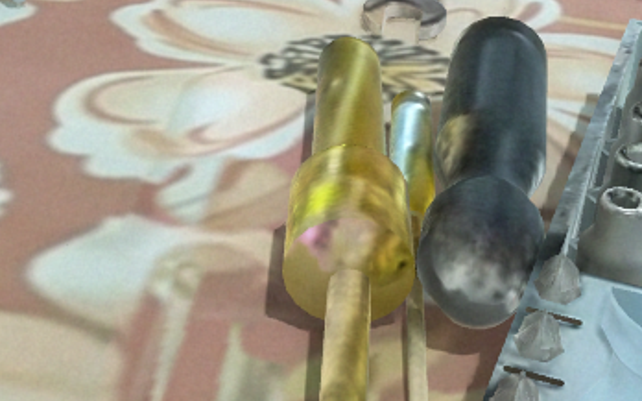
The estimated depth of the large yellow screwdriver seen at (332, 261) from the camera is 166 mm.
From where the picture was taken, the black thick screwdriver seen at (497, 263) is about 163 mm away.
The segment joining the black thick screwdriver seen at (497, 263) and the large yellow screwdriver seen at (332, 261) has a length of 26 mm.
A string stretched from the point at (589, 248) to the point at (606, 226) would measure 5 mm.
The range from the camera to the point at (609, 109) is 196 mm.
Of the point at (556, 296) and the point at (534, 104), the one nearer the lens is the point at (556, 296).
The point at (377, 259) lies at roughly 167 mm from the camera.
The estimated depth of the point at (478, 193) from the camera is 172 mm.
